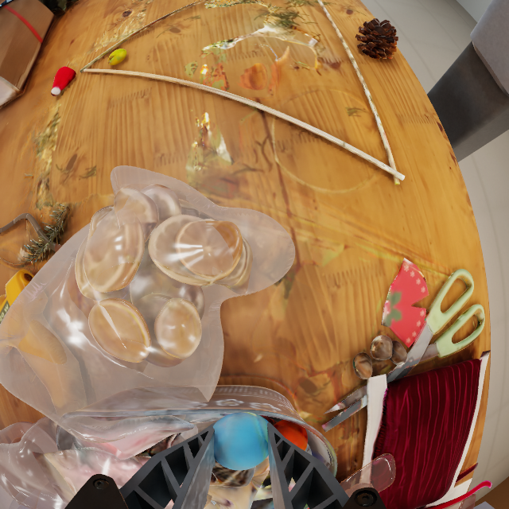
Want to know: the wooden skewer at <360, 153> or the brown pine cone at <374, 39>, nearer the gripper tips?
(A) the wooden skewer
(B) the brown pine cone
A
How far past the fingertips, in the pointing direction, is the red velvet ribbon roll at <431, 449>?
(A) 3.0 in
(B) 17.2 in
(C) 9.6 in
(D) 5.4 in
A
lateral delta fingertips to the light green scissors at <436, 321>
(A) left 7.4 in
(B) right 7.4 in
B
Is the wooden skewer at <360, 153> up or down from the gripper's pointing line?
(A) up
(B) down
A
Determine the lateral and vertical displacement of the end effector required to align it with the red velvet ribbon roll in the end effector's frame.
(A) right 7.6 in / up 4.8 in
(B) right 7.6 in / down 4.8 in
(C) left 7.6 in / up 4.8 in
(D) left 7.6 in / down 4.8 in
B
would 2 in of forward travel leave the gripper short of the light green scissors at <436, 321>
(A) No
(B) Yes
B
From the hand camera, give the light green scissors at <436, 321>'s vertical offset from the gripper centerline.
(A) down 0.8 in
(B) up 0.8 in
B
